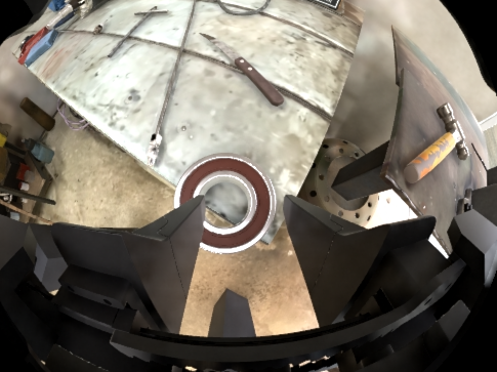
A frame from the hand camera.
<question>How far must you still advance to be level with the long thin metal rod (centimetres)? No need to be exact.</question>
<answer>12 cm</answer>
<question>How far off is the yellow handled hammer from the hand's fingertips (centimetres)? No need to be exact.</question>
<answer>22 cm</answer>
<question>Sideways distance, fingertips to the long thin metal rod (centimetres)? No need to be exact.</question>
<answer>left 10 cm</answer>
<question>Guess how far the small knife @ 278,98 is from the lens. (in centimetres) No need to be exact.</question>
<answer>23 cm</answer>
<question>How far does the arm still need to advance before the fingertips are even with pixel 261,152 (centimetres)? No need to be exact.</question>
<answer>12 cm</answer>
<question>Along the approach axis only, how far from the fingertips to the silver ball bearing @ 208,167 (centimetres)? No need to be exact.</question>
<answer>9 cm</answer>
